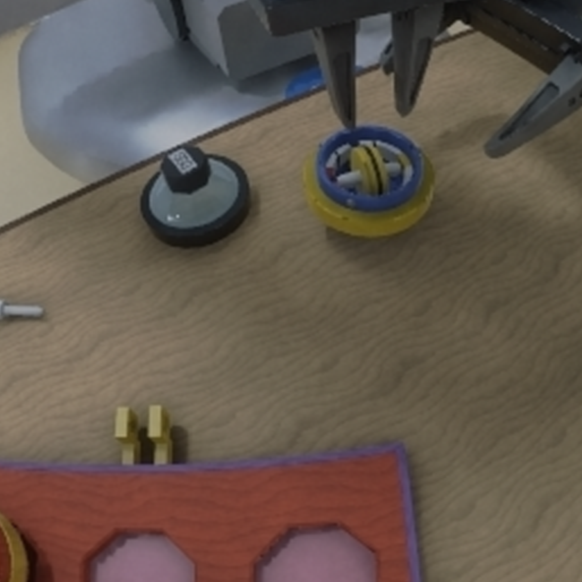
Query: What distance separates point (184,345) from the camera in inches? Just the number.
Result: 12
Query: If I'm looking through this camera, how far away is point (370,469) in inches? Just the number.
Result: 9
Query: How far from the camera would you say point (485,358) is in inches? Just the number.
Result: 11
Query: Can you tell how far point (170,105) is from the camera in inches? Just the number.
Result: 19
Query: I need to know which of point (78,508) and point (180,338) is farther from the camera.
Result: point (180,338)
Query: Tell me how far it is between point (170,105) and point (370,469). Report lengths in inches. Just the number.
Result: 15
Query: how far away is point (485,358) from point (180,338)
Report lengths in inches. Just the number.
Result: 7
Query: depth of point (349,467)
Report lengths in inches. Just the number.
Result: 9
